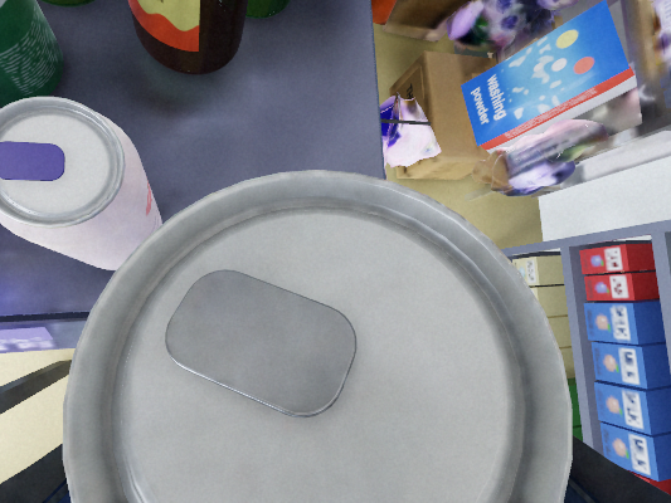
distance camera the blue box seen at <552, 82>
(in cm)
137.6 centimeters
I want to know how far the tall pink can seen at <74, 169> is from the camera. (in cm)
15.3 centimeters
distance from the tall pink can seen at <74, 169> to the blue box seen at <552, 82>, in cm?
153.6 centimeters
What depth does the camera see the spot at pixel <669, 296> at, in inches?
45.6 inches
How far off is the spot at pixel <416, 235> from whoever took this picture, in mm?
63 millimeters
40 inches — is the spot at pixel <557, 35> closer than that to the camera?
no
